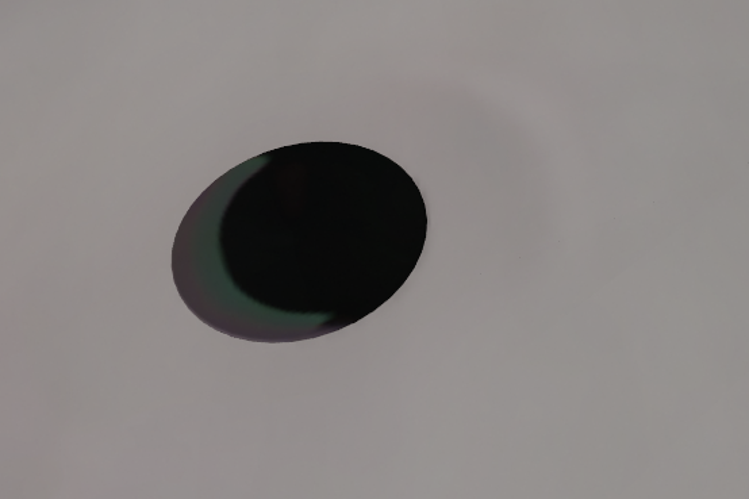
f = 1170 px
The black cable grommet at (294, 204) is roughly 5 cm across.
